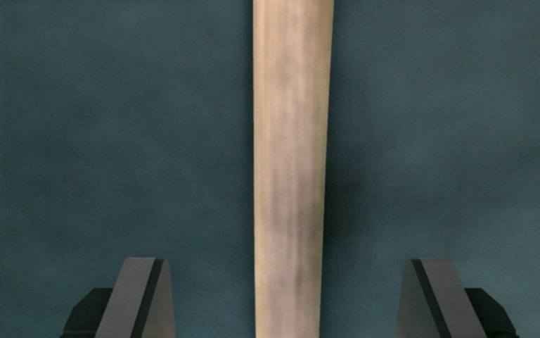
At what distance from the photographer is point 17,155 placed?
0.134 metres

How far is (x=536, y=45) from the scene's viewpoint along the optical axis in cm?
12.3

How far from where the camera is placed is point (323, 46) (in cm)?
11.0

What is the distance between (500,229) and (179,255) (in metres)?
0.076

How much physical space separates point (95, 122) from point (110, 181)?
1.5cm

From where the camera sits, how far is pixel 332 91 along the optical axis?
12.7 cm

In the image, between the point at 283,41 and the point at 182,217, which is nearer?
the point at 283,41

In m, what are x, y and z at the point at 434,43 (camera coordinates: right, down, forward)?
(0.033, -0.025, 0.123)

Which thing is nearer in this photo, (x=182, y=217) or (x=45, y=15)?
(x=45, y=15)

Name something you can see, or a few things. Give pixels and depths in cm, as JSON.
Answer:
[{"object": "drumstick", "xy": [292, 51], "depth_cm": 10.8}]

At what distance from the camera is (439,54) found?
124 millimetres

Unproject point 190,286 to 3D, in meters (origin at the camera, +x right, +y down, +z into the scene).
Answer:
(-0.020, 0.029, 0.151)

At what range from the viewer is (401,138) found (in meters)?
0.132

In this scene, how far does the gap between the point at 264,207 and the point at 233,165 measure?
0.59 inches

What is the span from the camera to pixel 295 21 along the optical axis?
0.347 ft

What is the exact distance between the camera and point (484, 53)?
12.4 cm
